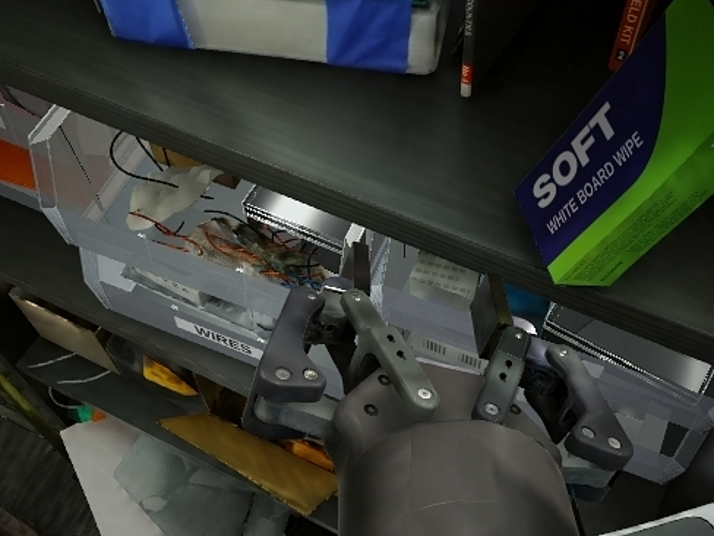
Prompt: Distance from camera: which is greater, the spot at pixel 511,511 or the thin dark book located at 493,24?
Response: the thin dark book located at 493,24

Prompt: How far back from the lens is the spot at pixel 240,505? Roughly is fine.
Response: 135 centimetres

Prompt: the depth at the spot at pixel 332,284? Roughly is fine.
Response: 34 centimetres

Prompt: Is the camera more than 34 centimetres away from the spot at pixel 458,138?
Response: yep

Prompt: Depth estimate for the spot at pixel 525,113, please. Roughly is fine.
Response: 47 centimetres

